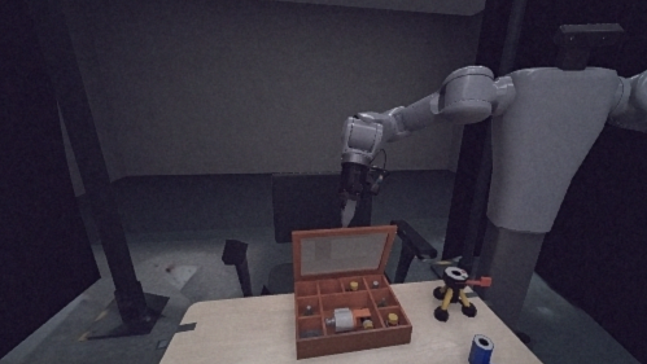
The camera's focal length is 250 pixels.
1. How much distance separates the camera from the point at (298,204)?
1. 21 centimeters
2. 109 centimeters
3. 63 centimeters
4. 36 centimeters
2
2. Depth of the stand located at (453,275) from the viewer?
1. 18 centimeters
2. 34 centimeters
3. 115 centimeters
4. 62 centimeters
4
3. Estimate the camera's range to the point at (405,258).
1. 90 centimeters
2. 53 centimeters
1
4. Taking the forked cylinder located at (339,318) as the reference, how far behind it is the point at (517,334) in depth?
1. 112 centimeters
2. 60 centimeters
2
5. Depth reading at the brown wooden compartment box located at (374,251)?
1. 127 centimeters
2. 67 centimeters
2
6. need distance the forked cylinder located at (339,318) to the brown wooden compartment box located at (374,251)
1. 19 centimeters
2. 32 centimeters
1
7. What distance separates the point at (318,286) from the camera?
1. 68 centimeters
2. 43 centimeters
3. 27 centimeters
1
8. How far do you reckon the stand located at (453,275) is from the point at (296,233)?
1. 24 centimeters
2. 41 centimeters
2
